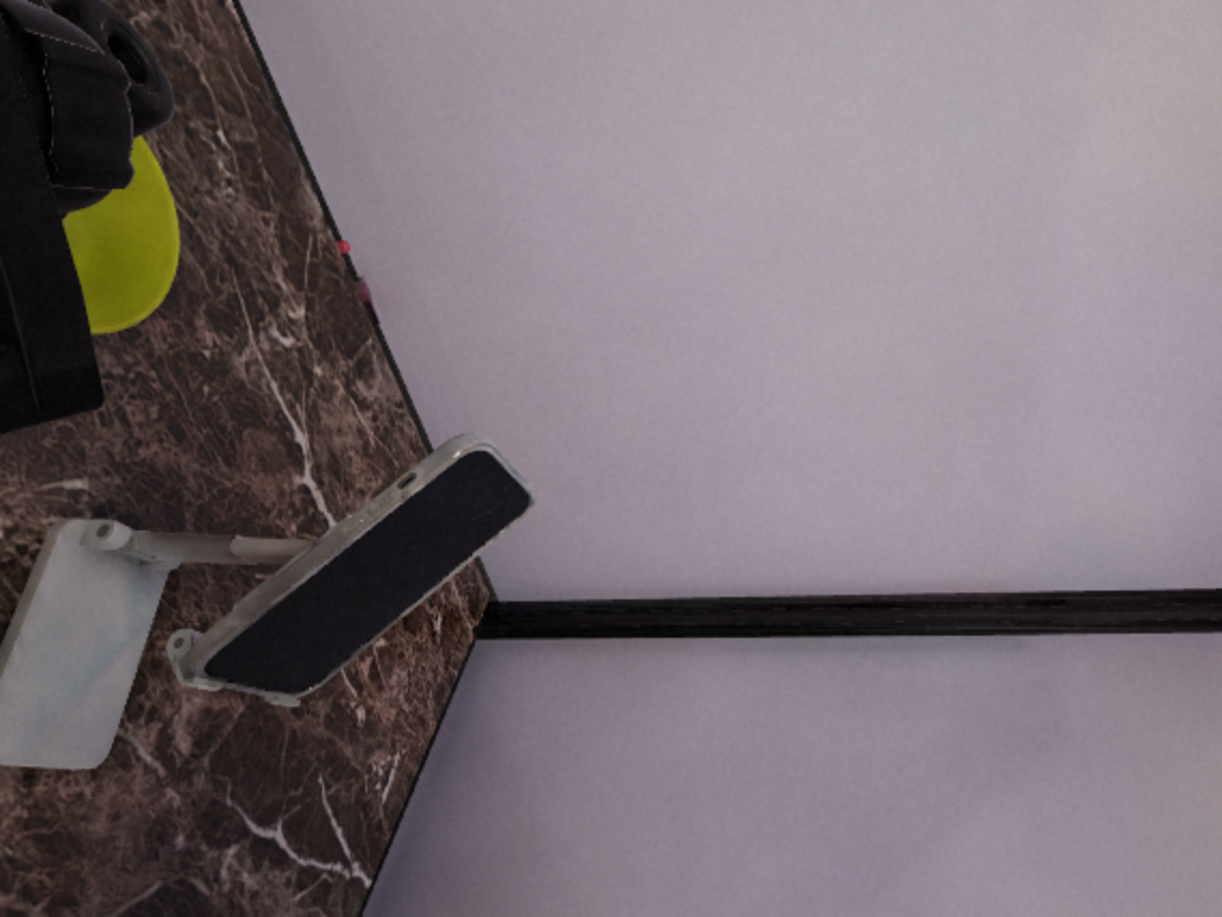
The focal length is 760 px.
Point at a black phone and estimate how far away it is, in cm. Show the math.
Pixel: (445, 520)
Opposite edges: (225, 689), (509, 461)
Apparent size = sqrt((509 - 225)^2 + (689 - 461)^2) = 364 px
Actual size ≈ 15.4 cm
Distance from the camera = focal length * actual size / apparent size = 760 * 15.4 / 364 = 32.2 cm
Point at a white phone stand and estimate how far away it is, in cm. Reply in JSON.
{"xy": [76, 636], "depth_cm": 35.5}
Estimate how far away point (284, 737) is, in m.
0.498
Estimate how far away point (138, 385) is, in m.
0.406
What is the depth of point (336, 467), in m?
0.566
